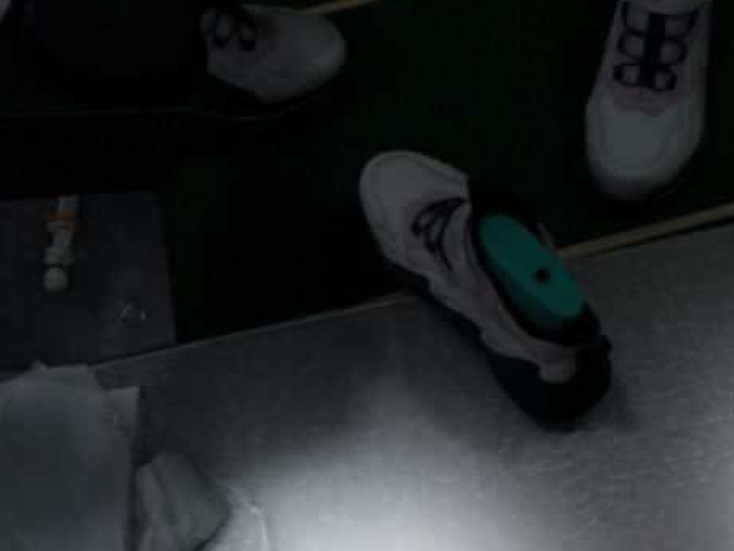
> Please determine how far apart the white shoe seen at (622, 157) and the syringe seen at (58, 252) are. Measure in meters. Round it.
0.47
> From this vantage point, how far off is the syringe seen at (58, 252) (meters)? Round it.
1.01
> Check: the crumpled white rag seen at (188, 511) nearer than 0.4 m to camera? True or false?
false
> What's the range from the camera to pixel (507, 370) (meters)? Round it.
0.90
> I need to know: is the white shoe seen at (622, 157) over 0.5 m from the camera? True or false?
true
